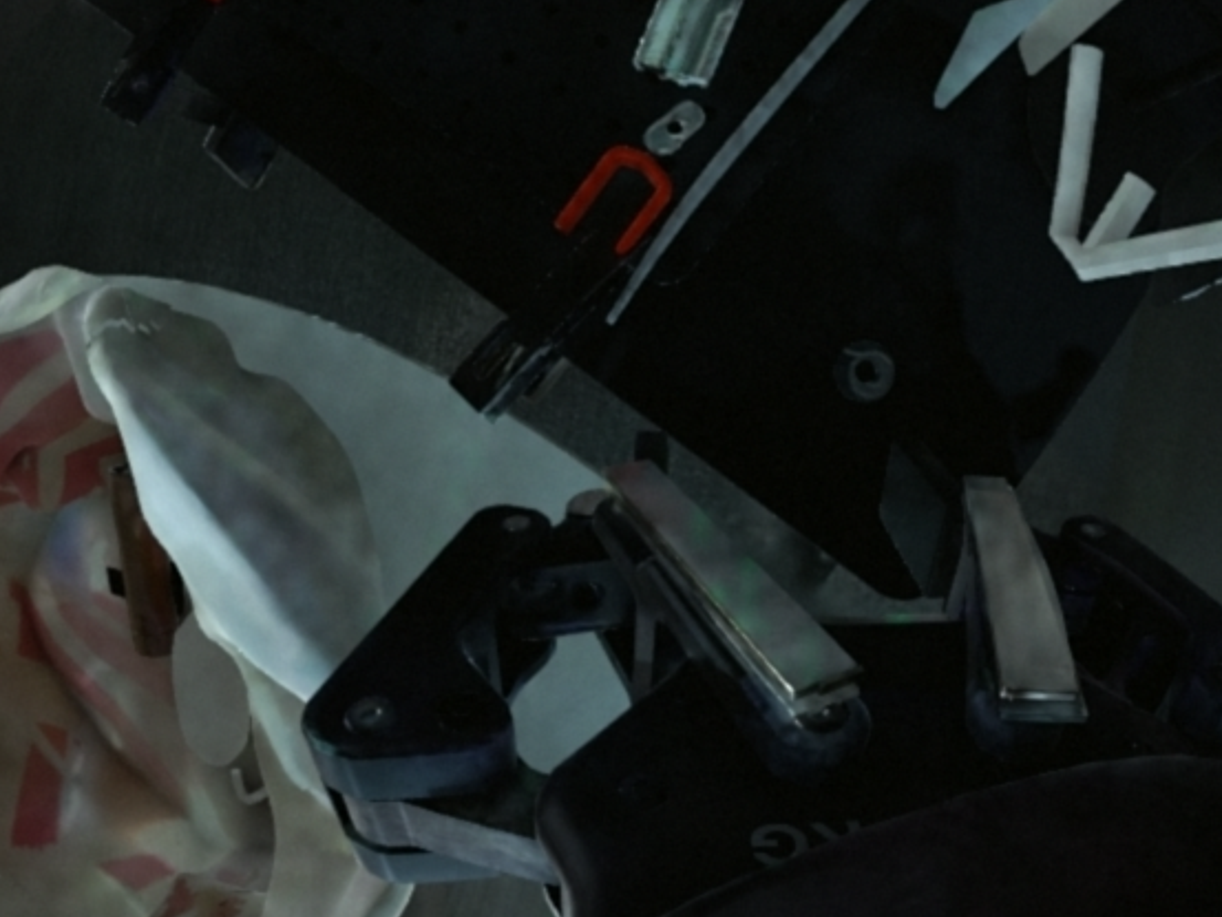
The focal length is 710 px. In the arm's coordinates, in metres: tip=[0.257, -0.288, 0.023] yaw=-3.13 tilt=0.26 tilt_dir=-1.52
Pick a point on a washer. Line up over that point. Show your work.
Washer: pixel (858, 352)
Spot straight below the gripper: (730, 418)
Gap right in the image ≈ 0.049 m
Gap up in the image ≈ 0.029 m
Image right, in the arm's axes = (cos(yaw), sin(yaw)) = (cos(-3.13), sin(-3.13)) = (-1.000, -0.012)
Image up, in the arm's axes = (-sin(yaw), cos(yaw)) = (0.012, -1.000)
Move = gap right × image right + gap up × image up = 0.049 × (-1.000, -0.012) + 0.029 × (0.012, -1.000) = (-0.049, -0.030) m
New position = tip + move = (0.257, -0.288) + (-0.049, -0.030) = (0.208, -0.318) m
Length of the move = √((-0.049)² + (-0.030)²) = 0.057 m
Already lined up (within 0.02 m)? 0.057 ≥ 0.02, so no
